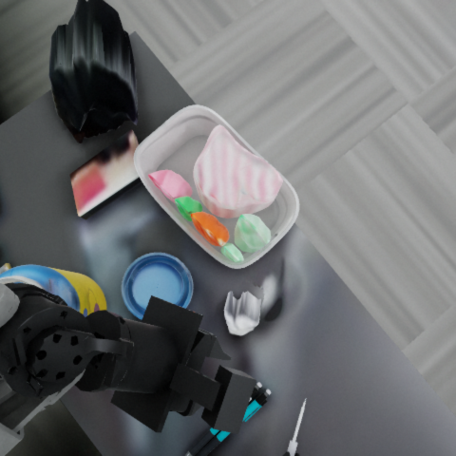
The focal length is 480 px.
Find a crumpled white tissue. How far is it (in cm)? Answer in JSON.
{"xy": [239, 321], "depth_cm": 64.0}
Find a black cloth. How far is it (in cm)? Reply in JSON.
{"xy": [93, 103], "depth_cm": 63.9}
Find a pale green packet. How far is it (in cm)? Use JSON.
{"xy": [251, 227], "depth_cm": 58.8}
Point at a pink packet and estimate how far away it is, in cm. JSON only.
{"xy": [176, 185], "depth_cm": 61.1}
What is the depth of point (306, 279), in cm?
67.5
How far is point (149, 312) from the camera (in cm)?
45.0
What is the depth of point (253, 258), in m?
0.610
